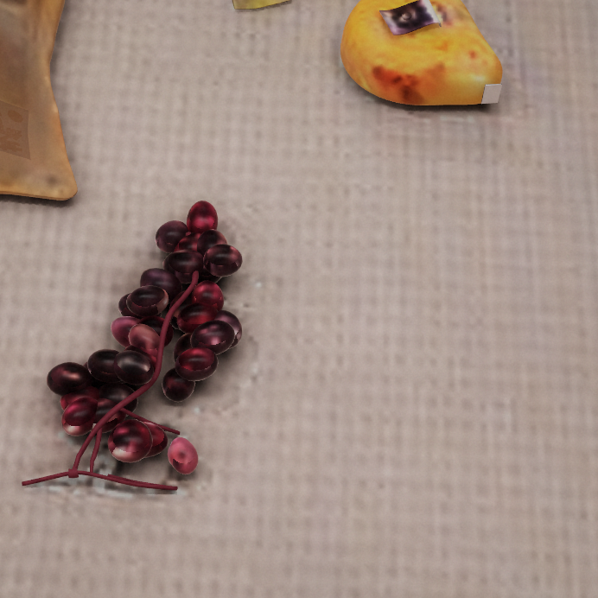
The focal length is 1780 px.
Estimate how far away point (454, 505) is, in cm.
86.5
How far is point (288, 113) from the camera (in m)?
0.990
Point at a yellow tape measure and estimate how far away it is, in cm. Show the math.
Pixel: (418, 59)
Edge pixels: (340, 52), (494, 52)
Apparent size = 494 - 340 = 154 px
Physical size ≈ 8.5 cm
Depth = focal length · physical size / apparent size = 1780 · 8.5 / 154 = 98.2 cm
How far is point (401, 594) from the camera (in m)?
0.837
